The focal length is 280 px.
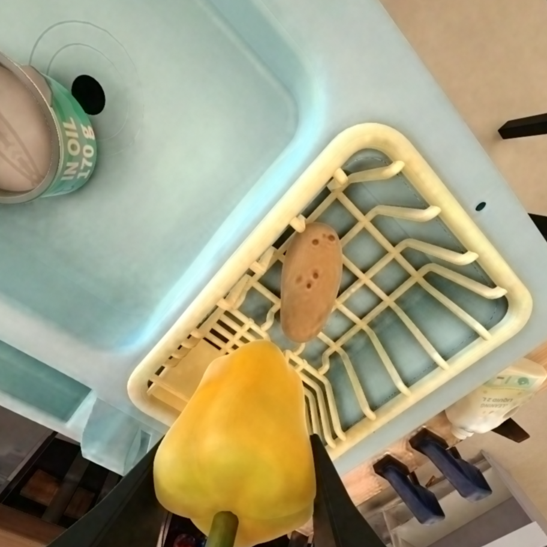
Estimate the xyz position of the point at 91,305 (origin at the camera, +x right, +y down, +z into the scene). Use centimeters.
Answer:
(-10.8, 2.0, 16.7)

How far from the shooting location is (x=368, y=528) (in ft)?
0.188

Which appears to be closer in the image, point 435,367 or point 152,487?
point 152,487

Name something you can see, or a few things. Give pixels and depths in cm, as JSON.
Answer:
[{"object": "blue clamp", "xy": [402, 485], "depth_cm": 27.2}, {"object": "yellow bell pepper", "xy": [243, 460], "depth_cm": 7.1}, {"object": "brown potato", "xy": [318, 270], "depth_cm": 14.4}, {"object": "yellow dish rack", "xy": [384, 140], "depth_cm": 10.5}]

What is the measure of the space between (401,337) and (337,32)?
165 millimetres

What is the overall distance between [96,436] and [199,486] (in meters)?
0.113

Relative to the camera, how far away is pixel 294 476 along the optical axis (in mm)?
72

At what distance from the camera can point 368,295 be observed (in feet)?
0.636

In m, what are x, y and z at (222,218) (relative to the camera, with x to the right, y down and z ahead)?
(-0.031, -0.033, 0.174)

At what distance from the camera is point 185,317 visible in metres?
0.131

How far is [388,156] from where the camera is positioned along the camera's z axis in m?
0.112

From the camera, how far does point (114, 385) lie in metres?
0.154

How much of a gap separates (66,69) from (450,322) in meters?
0.255

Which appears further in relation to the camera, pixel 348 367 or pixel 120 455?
pixel 348 367

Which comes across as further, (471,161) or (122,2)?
(122,2)

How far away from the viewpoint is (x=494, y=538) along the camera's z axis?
1.229 m

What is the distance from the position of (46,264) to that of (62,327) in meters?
0.044

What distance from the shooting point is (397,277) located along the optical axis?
0.189 meters
